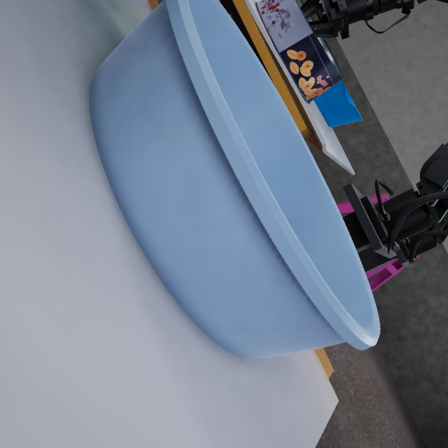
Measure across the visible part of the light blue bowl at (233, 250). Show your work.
Real span ≈ 15.8 cm
Opposite edges: (137, 24), (301, 352)
Span in the image = sqrt((301 - 137)^2 + (352 - 24)^2) = 367 px
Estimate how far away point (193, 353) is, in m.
0.244
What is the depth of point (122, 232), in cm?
23.6
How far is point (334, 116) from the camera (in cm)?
126.9
